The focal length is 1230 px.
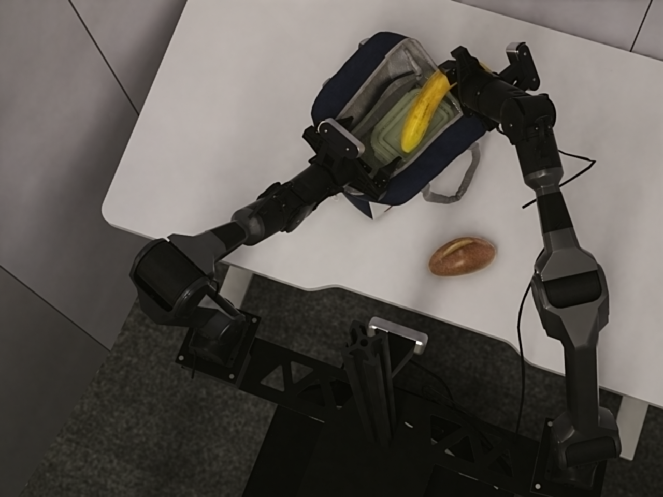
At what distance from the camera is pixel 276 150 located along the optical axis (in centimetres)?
219.1

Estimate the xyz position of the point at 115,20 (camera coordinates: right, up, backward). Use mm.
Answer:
(-373, 393, -2114)

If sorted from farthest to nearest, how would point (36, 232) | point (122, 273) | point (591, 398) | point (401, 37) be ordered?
point (122, 273) > point (36, 232) > point (401, 37) > point (591, 398)

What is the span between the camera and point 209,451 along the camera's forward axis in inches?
108.50

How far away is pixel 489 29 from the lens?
2.227m

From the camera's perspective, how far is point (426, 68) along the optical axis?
2082 mm

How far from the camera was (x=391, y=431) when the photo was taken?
2.090m

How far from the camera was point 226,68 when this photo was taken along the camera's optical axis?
223.9 centimetres

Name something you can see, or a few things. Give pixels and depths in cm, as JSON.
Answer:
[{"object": "yellow banana", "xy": [417, 114], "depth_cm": 191.4}]

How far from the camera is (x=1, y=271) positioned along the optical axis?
2082 mm

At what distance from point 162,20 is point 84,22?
30.3cm

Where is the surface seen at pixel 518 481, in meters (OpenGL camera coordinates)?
(0.314, -0.390, -2.055)

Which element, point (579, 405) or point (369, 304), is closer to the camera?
point (579, 405)

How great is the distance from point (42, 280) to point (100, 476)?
66.6cm

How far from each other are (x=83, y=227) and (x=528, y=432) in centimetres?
108.1

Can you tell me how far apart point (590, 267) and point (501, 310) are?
0.405 metres

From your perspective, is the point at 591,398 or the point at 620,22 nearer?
the point at 591,398

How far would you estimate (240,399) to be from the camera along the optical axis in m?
2.783
